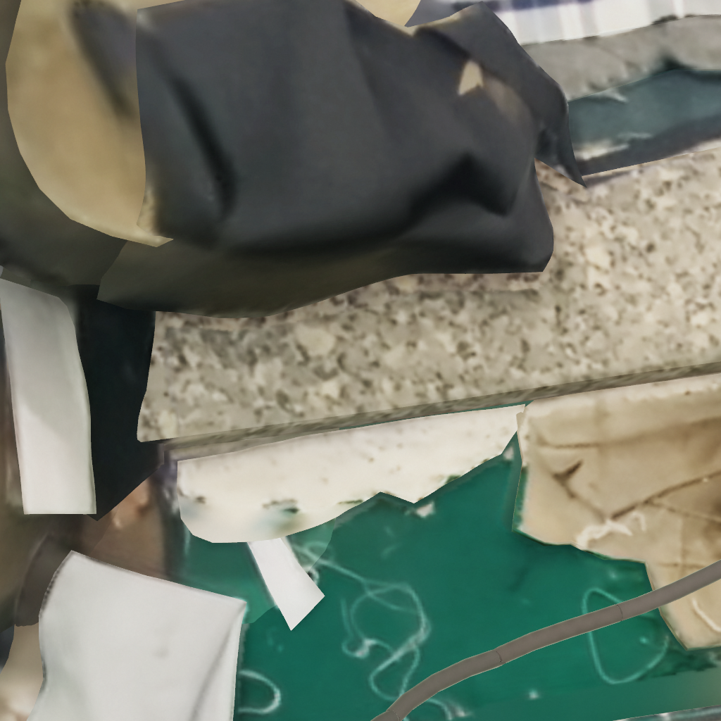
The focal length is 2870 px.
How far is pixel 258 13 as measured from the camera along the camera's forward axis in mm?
1344

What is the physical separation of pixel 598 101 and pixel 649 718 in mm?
313

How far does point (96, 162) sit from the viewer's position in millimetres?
1315

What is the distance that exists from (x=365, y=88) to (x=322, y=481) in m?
0.190

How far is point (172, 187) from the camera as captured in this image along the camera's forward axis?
1.304m

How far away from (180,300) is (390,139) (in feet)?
0.421

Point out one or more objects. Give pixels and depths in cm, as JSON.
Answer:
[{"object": "small white strip", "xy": [275, 574], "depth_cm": 136.4}, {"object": "white wadding", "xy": [410, 453], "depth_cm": 137.9}, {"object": "grey cord", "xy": [477, 660], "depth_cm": 104.6}]

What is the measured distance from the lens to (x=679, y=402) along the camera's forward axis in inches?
54.59

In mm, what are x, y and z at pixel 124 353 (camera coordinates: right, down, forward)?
(-112, -3, 1368)

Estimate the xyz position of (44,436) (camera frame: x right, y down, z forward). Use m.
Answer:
(-0.146, 0.035, 1.326)

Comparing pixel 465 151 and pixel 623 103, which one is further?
pixel 623 103

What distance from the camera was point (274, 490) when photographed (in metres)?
1.376

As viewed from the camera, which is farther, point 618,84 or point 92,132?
point 618,84

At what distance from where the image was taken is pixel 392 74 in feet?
4.398

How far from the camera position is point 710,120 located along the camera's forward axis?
1418mm

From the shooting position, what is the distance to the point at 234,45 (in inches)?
52.53

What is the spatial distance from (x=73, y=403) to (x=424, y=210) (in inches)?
7.41
